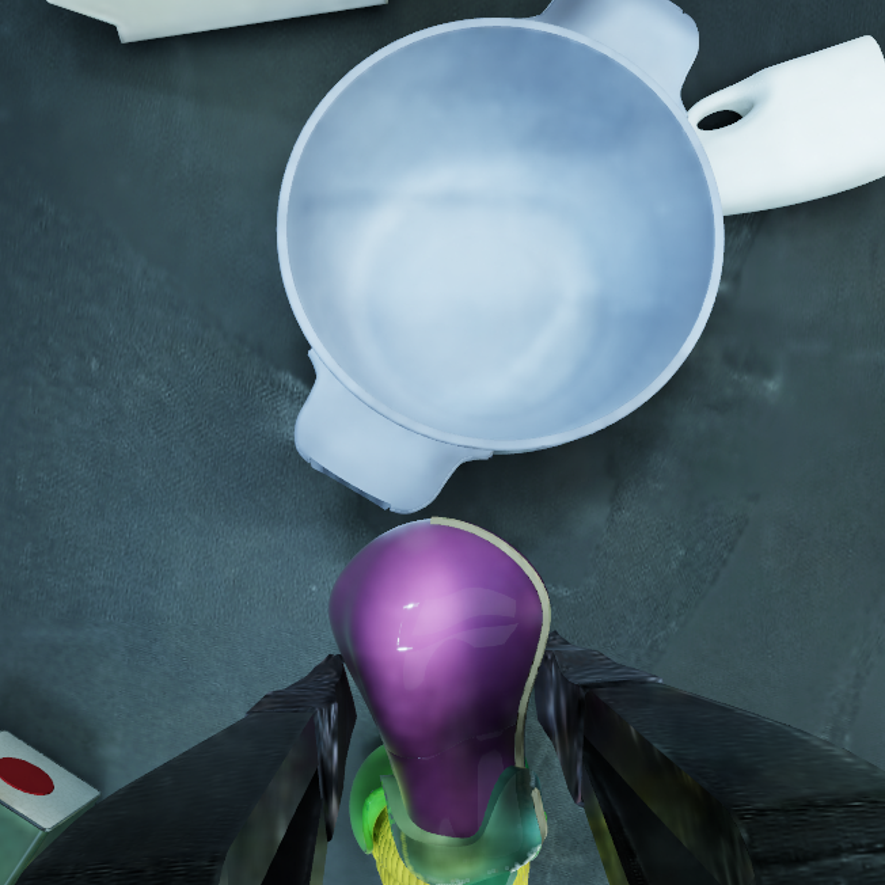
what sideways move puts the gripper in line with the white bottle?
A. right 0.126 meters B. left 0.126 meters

A.

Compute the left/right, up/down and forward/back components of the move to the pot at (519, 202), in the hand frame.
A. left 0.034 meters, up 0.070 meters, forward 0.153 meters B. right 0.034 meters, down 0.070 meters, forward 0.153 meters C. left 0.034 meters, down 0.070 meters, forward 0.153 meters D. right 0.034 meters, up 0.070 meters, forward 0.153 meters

D.

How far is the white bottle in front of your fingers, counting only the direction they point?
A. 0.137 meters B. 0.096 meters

A.

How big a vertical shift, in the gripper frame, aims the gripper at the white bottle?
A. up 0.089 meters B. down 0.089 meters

A.

